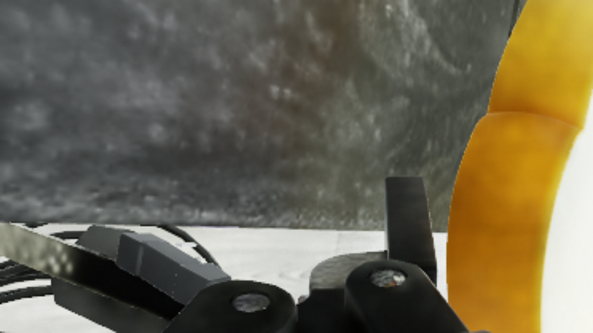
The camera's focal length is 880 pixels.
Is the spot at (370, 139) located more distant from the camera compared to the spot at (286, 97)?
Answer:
Yes
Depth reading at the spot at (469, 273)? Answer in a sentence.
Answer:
From where the picture was taken, the spot at (469, 273) is about 6.8 in away.
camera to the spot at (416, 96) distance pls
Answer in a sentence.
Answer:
The spot at (416, 96) has a depth from the camera of 7.8 in.
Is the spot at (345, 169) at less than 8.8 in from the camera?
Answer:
Yes
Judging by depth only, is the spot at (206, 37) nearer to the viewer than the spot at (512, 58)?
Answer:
Yes
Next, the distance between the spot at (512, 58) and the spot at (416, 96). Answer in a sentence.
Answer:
The Euclidean distance from the spot at (512, 58) to the spot at (416, 96) measures 1.0 in.
